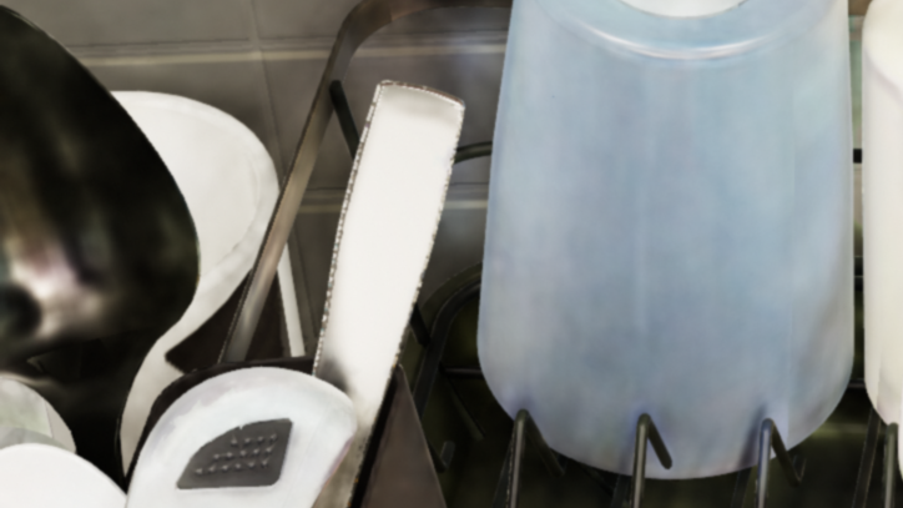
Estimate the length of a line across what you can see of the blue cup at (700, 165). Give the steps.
True span ≈ 8.0 cm
Endpoints: (491, 165), (852, 165)
Apparent span = 852 - 491 = 361 px
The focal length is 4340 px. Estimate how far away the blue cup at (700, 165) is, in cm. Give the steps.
Depth = focal length · true span / apparent span = 4340 · 8.0 / 361 = 96.2 cm
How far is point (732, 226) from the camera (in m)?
0.934
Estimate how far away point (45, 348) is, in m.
0.836
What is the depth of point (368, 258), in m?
0.792
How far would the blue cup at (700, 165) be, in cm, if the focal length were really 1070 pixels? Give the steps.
Depth = focal length · true span / apparent span = 1070 · 8.0 / 361 = 23.7 cm
